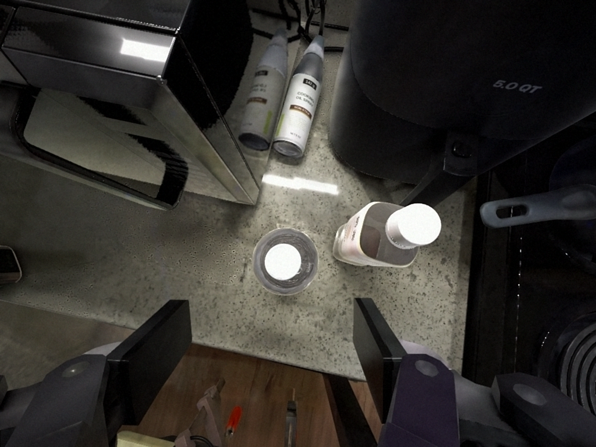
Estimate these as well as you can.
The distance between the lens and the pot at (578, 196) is 24.1 centimeters.
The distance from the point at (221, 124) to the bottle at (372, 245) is 16.4 centimeters.
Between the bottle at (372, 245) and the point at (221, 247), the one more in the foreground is the bottle at (372, 245).
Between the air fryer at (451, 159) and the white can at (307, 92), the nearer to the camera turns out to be the air fryer.
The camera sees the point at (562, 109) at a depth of 19.6 centimeters.
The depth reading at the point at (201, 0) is 13.1 centimeters.
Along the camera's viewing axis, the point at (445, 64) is 17.9 centimeters out.
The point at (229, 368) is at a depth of 114.1 centimeters.
